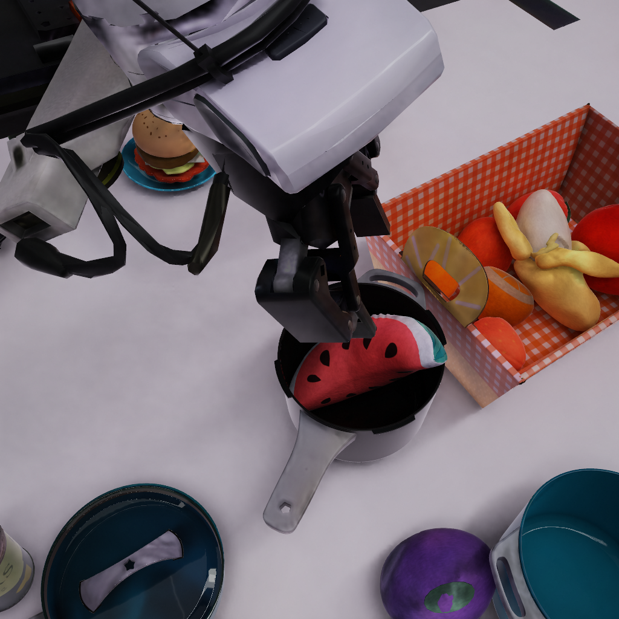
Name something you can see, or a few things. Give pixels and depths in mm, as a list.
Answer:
- teal pan (199, 505): 445 mm

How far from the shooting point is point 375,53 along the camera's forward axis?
0.624 ft

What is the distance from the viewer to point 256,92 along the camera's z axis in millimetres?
193

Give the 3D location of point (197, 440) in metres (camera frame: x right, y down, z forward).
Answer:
(-0.084, 0.099, 0.504)

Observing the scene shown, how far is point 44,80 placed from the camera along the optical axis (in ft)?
2.351

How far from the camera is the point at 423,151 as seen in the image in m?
0.712

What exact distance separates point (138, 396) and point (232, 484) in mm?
105

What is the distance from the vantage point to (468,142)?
724 millimetres

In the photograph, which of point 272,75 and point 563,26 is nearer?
point 272,75

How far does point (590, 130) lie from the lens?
0.609 meters

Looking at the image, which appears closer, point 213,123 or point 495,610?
point 213,123

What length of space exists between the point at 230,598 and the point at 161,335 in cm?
21.9

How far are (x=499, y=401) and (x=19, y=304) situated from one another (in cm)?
40.9

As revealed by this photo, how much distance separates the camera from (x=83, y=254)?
1.988ft

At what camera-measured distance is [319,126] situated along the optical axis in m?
0.188

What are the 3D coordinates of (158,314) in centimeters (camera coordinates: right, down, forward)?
(-12.9, 0.4, 57.1)

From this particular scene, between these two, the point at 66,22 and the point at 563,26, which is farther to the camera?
the point at 563,26

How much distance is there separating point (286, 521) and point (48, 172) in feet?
0.818
